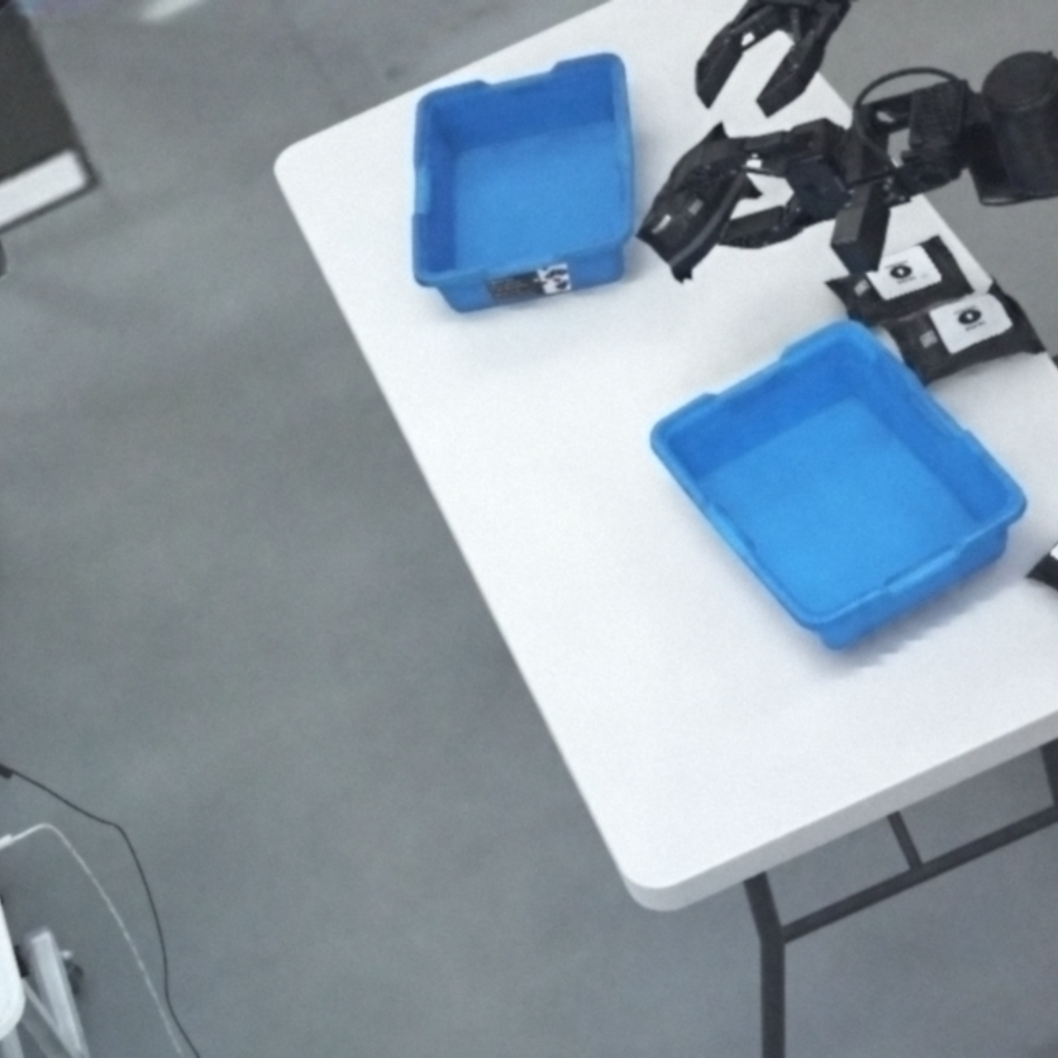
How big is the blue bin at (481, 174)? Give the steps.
Real size ≈ 24.3 cm
Edges: (413, 205), (634, 163)
Size in pixels = √((634 − 413)² + (205 − 163)²) = 225 px
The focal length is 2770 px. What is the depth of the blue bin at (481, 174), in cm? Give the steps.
Distance from the camera = focal length × real size ÷ size in pixels = 2770 × 24.3 ÷ 225 = 299.2 cm
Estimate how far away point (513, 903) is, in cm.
338.4
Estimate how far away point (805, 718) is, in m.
2.472
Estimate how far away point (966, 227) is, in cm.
393.6
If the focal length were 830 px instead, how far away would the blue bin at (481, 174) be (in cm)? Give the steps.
Distance from the camera = focal length × real size ÷ size in pixels = 830 × 24.3 ÷ 225 = 89.6 cm
